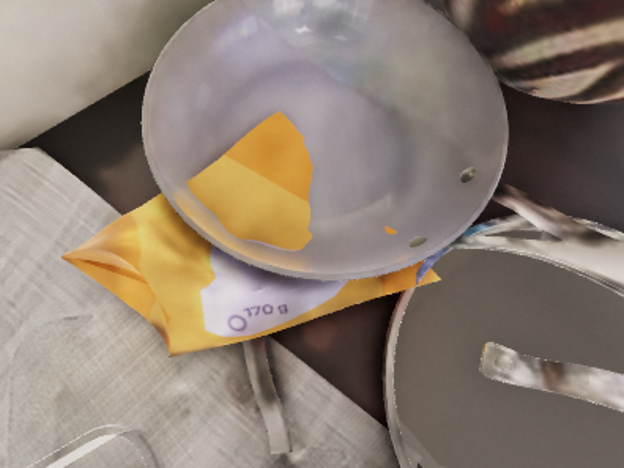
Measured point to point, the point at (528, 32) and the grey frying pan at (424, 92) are 0.076 meters apart.
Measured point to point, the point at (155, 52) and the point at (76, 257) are 0.185 meters apart.
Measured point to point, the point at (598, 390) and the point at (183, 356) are 0.200 meters apart.
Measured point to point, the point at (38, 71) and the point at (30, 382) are 0.196 meters apart.
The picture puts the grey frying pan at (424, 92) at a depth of 0.243 meters.
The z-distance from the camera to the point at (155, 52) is 0.247 meters.
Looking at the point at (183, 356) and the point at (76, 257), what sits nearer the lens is the point at (76, 257).
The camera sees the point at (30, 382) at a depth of 0.162 meters.
